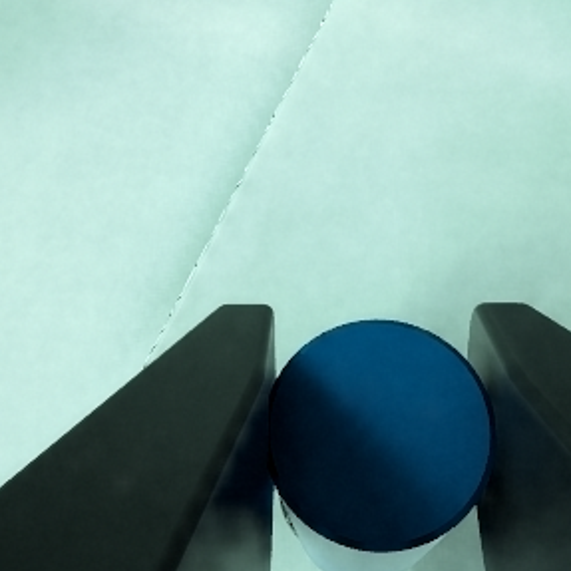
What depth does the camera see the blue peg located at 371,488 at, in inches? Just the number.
2.4
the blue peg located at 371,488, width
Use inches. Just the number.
0.6
